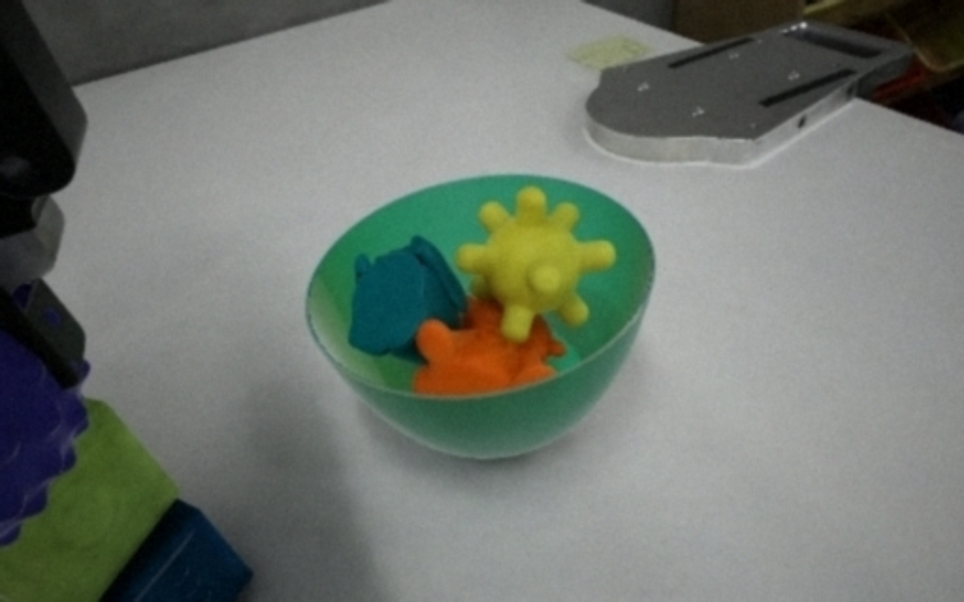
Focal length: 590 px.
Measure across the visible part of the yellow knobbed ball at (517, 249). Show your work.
Physical span ≈ 7.5 cm
Edge pixels: (480, 210), (585, 320)
Apparent span = √((585 − 480)² + (320 − 210)²) = 152 px
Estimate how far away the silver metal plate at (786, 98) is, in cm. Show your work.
Physical span ≈ 28.1 cm
Edge pixels: (593, 139), (912, 56)
Apparent span = √((912 − 593)² + (139 − 56)²) = 330 px
Depth = focal length × physical span ÷ apparent span = 590 × 28.1 ÷ 330 = 50.2 cm
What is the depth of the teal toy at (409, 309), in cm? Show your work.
Physical span ≈ 6.1 cm
Edge pixels: (405, 362), (415, 235)
Apparent span = √((415 − 405)² + (362 − 235)²) = 127 px
Depth = focal length × physical span ÷ apparent span = 590 × 6.1 ÷ 127 = 28.3 cm
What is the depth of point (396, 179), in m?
0.50
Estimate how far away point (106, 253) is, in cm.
47.4
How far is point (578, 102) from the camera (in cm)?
56.1
